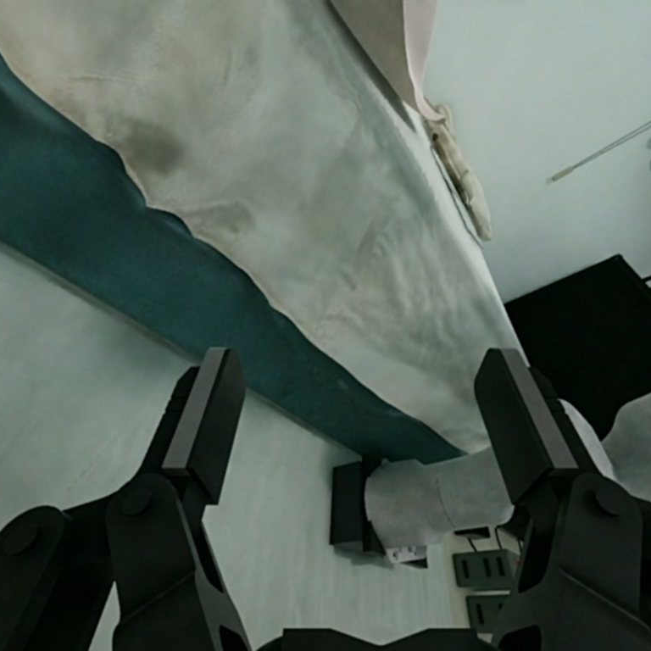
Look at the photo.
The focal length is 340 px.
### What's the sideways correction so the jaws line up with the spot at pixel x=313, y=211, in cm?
Should be 4 centimeters to the left.

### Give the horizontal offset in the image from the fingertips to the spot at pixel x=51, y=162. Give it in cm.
From here, 28 centimeters to the left.

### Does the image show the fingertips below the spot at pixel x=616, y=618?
No.

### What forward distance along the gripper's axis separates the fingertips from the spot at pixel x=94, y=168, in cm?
Approx. 27 centimeters.

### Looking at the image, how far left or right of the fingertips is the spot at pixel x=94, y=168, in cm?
24 centimeters to the left, approximately.

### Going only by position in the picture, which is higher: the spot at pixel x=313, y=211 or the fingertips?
In the picture, the spot at pixel x=313, y=211 appears higher than the fingertips.

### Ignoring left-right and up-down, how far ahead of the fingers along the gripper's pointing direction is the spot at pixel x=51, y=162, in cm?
Approx. 27 centimeters.

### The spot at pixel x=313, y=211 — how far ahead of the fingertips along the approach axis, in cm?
29 centimeters.

